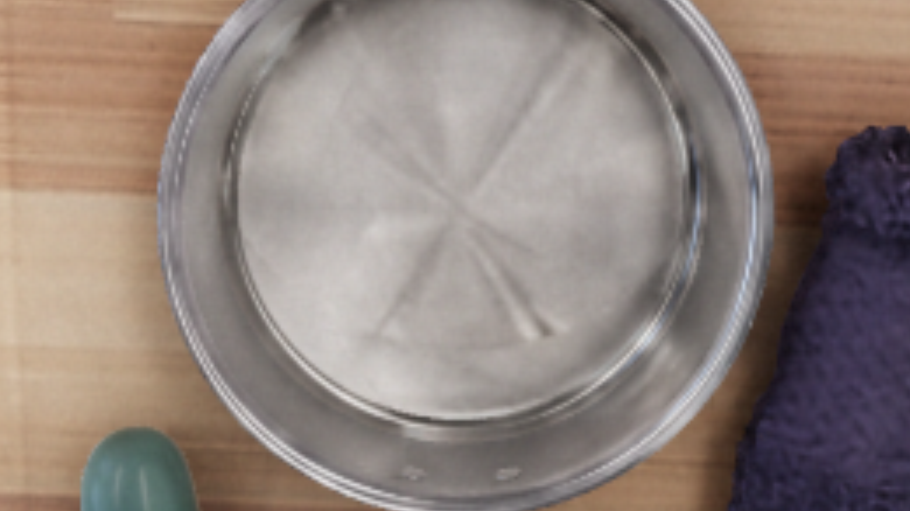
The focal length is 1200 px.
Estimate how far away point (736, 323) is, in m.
0.197
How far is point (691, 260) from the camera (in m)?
0.222
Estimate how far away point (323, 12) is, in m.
0.211
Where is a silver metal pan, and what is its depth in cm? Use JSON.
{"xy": [372, 257], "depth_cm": 22.3}
